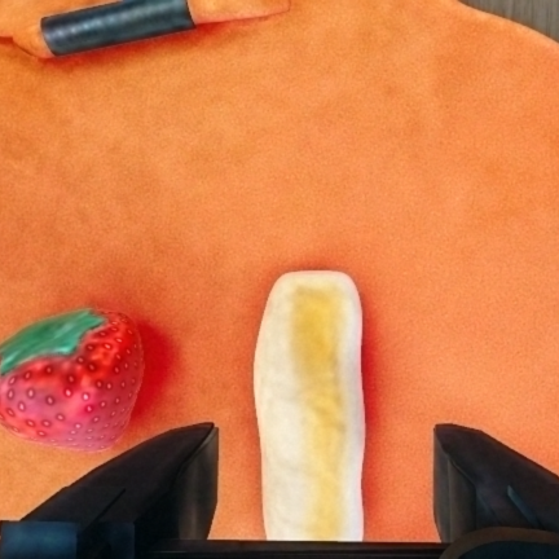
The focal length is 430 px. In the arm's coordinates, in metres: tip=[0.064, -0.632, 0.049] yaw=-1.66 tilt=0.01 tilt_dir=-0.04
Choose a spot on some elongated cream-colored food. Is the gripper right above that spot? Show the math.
Elongated cream-colored food: at (309, 401)
Where the gripper would land: (326, 440)
Offset right in the picture ≈ -0.005 m
Offset up in the picture ≈ 0.011 m
Picture right, in the arm's axes = (cos(yaw), sin(yaw)) = (cos(-1.66), sin(-1.66)) = (-0.089, -0.996)
Picture up, in the arm's axes = (-sin(yaw), cos(yaw)) = (0.996, -0.089)
Move = offset right · picture right + offset up · picture up = -0.005 · (-0.089, -0.996) + 0.011 · (0.996, -0.089) = (0.011, 0.004) m
Target = tip + move = (0.064, -0.632) + (0.011, 0.004) = (0.075, -0.628) m
Length of the move = √(0.011² + 0.004²) = 0.012 m
Lined up (within 0.02 m)? 0.012 < 0.02, so yes
